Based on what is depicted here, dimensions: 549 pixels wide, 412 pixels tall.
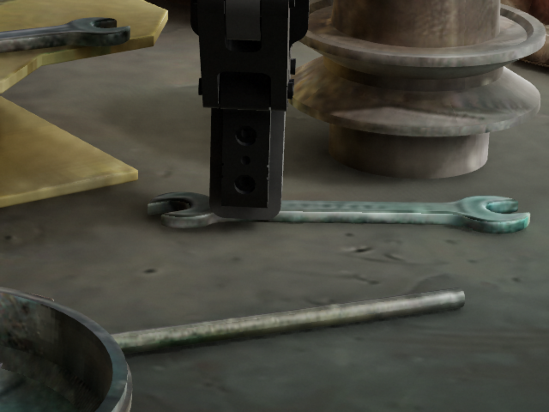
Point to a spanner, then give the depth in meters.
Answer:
[485, 215], 0.607 meters

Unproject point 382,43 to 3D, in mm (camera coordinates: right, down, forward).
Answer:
(35, -53, 637)

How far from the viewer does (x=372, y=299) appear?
539 millimetres

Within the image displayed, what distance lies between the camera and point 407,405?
1.609 ft

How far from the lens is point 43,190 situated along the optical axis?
618 mm

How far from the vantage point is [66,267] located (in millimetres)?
568

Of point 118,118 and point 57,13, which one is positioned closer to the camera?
point 57,13

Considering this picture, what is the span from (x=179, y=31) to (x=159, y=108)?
0.11 meters

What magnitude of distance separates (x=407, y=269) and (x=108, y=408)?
6.80 inches

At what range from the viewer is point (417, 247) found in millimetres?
592

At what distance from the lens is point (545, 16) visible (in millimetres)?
827

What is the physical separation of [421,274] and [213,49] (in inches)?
3.81

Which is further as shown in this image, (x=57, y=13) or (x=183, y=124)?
(x=183, y=124)

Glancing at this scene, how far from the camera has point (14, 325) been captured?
48.0cm

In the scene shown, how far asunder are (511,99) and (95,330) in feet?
0.76

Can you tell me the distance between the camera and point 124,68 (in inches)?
29.94

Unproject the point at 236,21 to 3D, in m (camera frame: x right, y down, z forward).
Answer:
(-0.010, -0.049, 0.517)

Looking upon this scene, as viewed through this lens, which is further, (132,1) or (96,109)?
(96,109)
